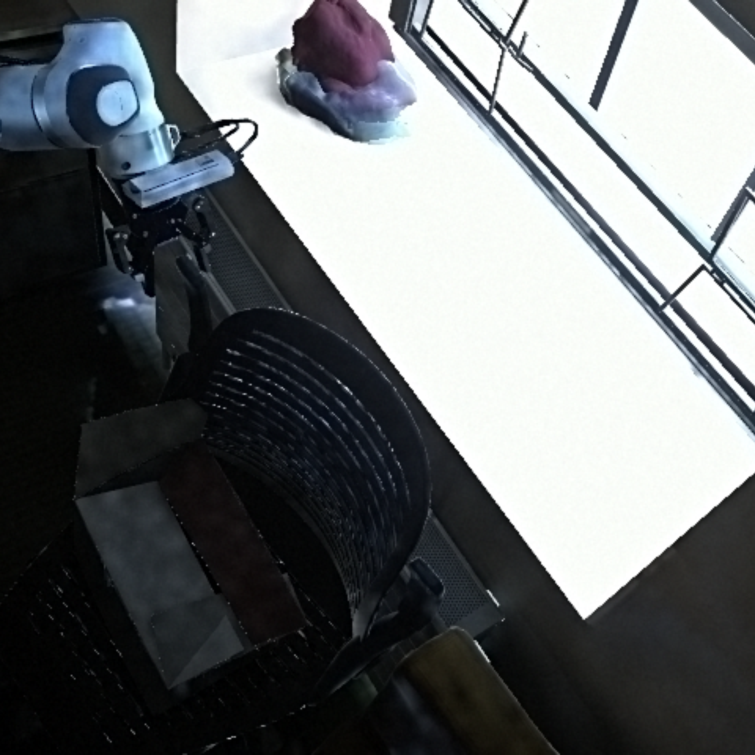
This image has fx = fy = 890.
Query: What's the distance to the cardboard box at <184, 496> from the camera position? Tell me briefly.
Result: I'd say 138 centimetres.
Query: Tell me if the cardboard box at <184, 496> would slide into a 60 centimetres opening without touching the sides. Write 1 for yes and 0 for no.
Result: 1
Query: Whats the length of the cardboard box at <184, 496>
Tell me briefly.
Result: Roughly 42 centimetres at its longest.
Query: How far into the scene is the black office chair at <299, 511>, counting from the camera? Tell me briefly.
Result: Close to 153 centimetres.
